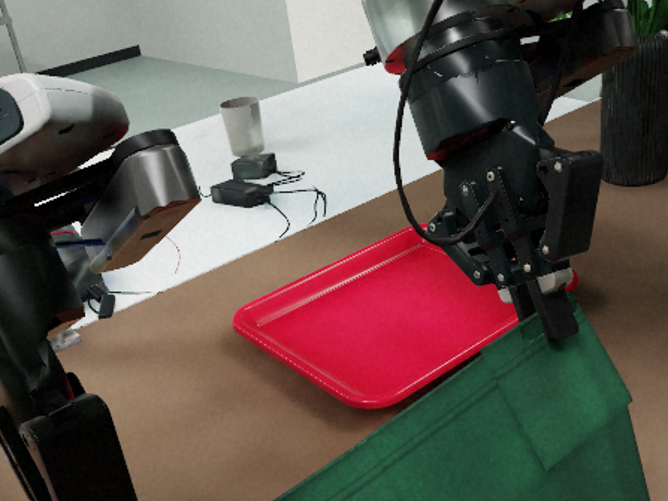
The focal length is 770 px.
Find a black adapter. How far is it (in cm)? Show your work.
Position in the image: (257, 165)
Edges: (231, 168), (276, 165)
Apparent size = √((276 − 231)² + (168 − 165)²) = 45 px
True size ≈ 8.1 cm
Distance from the camera = focal length × true size ÷ apparent size = 770 × 8.1 ÷ 45 = 138.6 cm
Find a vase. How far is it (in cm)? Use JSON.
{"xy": [652, 71], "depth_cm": 104.0}
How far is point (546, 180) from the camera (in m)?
0.42
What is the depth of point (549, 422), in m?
0.44
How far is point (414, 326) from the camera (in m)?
0.87
